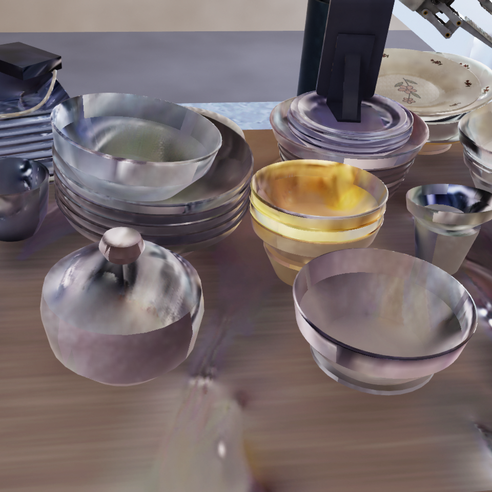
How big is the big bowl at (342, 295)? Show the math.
Physical size ≈ 15.6 cm
Opposite edges: (296, 321), (477, 321)
Apparent size = 477 - 296 = 181 px
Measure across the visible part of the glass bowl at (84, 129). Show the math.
Physical size ≈ 15.8 cm
Opposite edges: (52, 134), (213, 160)
Apparent size = √((213 - 52)² + (160 - 134)²) = 163 px
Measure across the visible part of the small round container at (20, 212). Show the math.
Physical size ≈ 10.0 cm
Opposite edges: (7, 157), (7, 241)
Apparent size = 241 - 157 = 84 px
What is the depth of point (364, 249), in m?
0.746
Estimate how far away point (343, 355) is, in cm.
63.4
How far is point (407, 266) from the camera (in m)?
0.741
